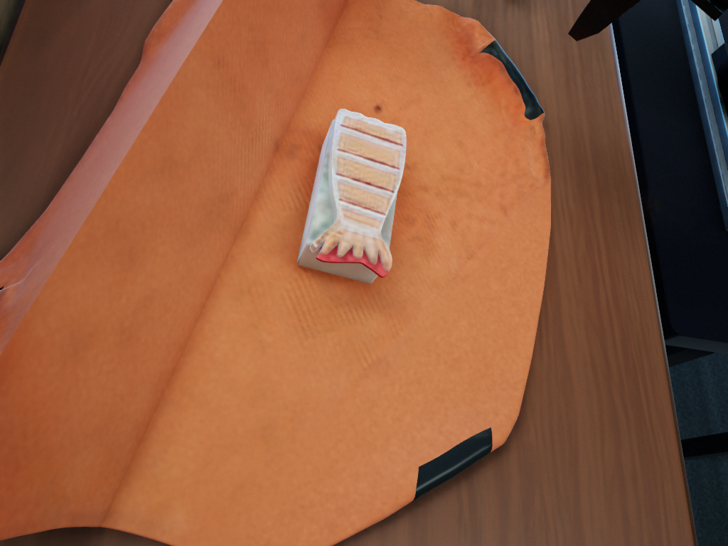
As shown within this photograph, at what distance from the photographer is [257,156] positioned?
0.865ft

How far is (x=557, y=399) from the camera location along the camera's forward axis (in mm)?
276

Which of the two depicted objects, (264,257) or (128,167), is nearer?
(128,167)

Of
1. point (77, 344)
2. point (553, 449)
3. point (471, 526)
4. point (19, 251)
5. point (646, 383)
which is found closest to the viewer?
point (77, 344)

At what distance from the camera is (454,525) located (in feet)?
0.785

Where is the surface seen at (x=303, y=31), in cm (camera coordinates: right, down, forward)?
(-2.9, -11.8, 28.8)

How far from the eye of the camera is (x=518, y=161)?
32.2cm

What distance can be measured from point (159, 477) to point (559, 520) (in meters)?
0.166

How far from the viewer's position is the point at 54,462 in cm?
17.9

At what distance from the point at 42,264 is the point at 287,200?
11.2cm

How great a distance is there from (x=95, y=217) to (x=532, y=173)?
227 mm

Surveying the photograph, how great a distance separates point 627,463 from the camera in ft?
0.897

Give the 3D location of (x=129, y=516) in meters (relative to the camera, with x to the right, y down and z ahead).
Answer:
(-0.082, 0.084, 0.205)

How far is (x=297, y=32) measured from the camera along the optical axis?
0.925ft

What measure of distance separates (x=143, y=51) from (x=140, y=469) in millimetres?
188

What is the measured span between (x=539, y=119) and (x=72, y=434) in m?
0.277

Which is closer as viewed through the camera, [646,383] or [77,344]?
[77,344]

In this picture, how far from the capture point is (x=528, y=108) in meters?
0.332

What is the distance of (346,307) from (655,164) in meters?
0.292

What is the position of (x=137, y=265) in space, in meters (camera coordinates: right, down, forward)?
(-0.077, -0.003, 0.201)

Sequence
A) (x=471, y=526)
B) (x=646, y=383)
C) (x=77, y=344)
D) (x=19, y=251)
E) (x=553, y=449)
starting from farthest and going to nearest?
(x=646, y=383) → (x=553, y=449) → (x=471, y=526) → (x=19, y=251) → (x=77, y=344)

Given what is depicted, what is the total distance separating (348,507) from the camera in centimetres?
22.6
